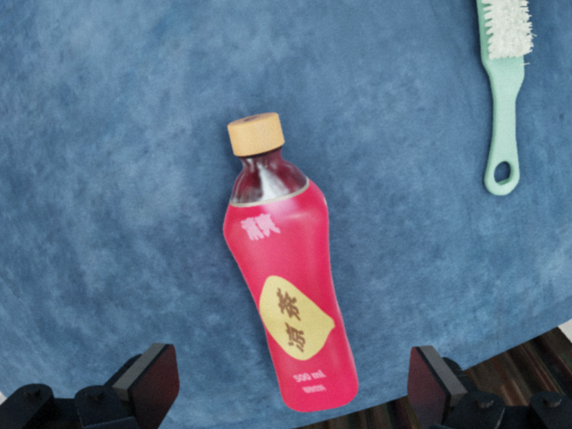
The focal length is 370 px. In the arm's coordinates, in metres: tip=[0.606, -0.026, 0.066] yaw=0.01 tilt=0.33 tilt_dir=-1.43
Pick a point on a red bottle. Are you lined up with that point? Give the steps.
Red bottle: pixel (277, 257)
Going straight down, the gripper lands at: (291, 255)
Error right in the image ≈ -0.008 m
Error up in the image ≈ -0.001 m
Image right, in the arm's axes = (cos(yaw), sin(yaw)) = (cos(0.01), sin(0.01)) = (1.000, 0.010)
Image up, in the arm's axes = (-sin(yaw), cos(yaw)) = (-0.010, 1.000)
Move = error right × image right + error up × image up = -0.008 × (1.000, 0.010) + (-0.001) × (-0.010, 1.000) = (-0.008, -0.001) m
Goal = tip + move = (0.606, -0.026) + (-0.008, -0.001) = (0.598, -0.027) m
Length of the move = √((-0.008)² + (-0.001)²) = 0.008 m
Lined up (within 0.02 m)? 0.008 < 0.02, so yes
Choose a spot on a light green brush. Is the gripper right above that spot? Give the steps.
Light green brush: pixel (506, 27)
Going straight down, the gripper lands at: (291, 255)
Error right in the image ≈ 0.136 m
Error up in the image ≈ 0.136 m
Image right, in the arm's axes = (cos(yaw), sin(yaw)) = (cos(0.01), sin(0.01)) = (1.000, 0.010)
Image up, in the arm's axes = (-sin(yaw), cos(yaw)) = (-0.010, 1.000)
Move = error right × image right + error up × image up = 0.136 × (1.000, 0.010) + 0.136 × (-0.010, 1.000) = (0.135, 0.137) m
Goal = tip + move = (0.606, -0.026) + (0.135, 0.137) = (0.741, 0.111) m
Length of the move = √(0.135² + 0.137²) = 0.192 m
Lined up (within 0.02 m)? 0.192 ≥ 0.02, so no
